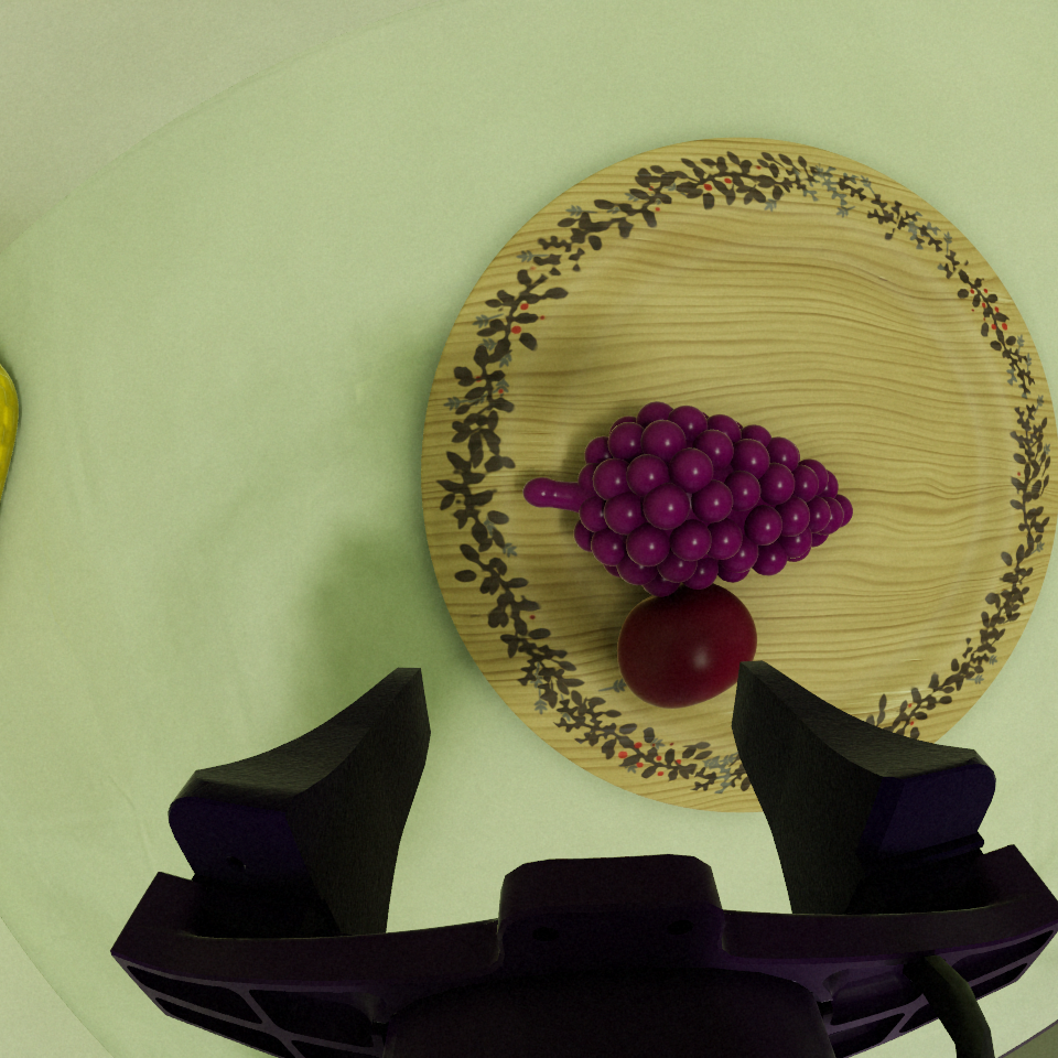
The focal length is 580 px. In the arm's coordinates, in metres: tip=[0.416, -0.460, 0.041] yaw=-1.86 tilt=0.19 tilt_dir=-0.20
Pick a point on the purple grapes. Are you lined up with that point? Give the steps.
Purple grapes: at (720, 516)
Where the gripper would land: (578, 607)
Offset right in the image ≈ 0.045 m
Offset up in the image ≈ 0.042 m
Image right, in the arm's axes = (cos(yaw), sin(yaw)) = (cos(-1.86), sin(-1.86)) = (-0.285, -0.958)
Image up, in the arm's axes = (-sin(yaw), cos(yaw)) = (0.958, -0.285)
Move = offset right * image right + offset up * image up = 0.045 * (-0.285, -0.958) + 0.042 * (0.958, -0.285) = (0.027, -0.055) m
New position = tip + move = (0.416, -0.460) + (0.027, -0.055) = (0.443, -0.515) m
Length of the move = sqrt(0.027^2 + (-0.055)^2) = 0.061 m
Lined up (within 0.02 m)? 0.061 >= 0.02, so no
